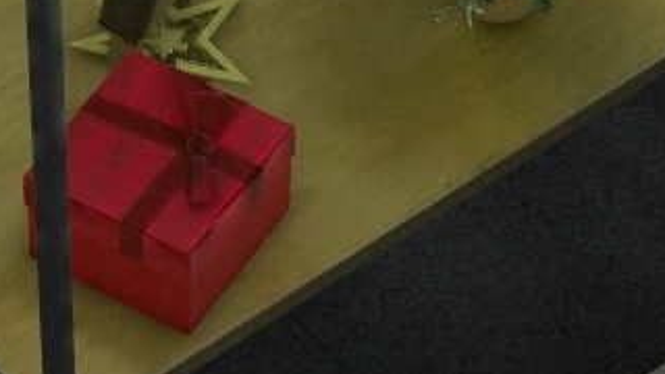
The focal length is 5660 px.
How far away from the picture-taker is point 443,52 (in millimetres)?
4549

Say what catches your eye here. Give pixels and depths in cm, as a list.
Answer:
- red gift box lid (150, 183): 433.0 cm

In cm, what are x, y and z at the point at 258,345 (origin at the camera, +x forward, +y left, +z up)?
(528.8, 6.9, -14.9)

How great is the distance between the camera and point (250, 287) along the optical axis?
4.398m

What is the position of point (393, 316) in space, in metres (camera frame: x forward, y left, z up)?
(5.312, -0.058, -0.122)

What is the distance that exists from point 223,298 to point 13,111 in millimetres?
251

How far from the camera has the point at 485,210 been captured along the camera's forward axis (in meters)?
5.392

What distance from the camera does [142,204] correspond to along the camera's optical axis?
4.316 metres

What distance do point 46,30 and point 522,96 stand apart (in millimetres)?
820

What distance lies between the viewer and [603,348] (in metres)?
5.292

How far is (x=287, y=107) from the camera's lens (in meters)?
4.512

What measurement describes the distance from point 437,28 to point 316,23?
97 mm

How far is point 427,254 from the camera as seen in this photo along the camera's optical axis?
535.8 cm

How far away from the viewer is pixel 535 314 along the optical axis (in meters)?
5.315
